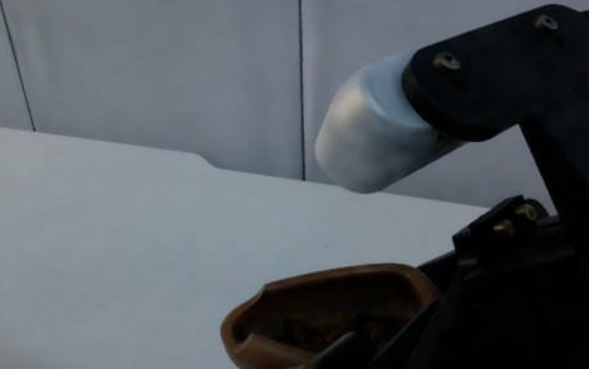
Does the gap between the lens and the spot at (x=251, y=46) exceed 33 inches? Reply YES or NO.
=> NO
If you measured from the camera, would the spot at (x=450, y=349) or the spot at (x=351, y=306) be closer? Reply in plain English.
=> Measured from the camera, the closer of the spot at (x=450, y=349) and the spot at (x=351, y=306) is the spot at (x=450, y=349).
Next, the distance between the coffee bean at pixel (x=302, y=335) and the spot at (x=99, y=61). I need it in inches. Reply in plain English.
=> In the real scene, the coffee bean at pixel (x=302, y=335) and the spot at (x=99, y=61) are separated by 20.6 inches, point to point.
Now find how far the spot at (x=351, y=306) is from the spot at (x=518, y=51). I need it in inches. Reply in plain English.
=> As the crow flies, the spot at (x=518, y=51) to the spot at (x=351, y=306) is 6.0 inches.
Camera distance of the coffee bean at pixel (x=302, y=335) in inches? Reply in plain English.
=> Relative to the camera, the coffee bean at pixel (x=302, y=335) sits at a depth of 9.5 inches.
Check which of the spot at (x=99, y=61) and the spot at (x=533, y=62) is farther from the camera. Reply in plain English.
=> Of the spot at (x=99, y=61) and the spot at (x=533, y=62), the more remote from the camera is the spot at (x=99, y=61).
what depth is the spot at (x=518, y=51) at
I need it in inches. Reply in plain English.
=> Looking through the camera, the spot at (x=518, y=51) is about 5.5 inches away.
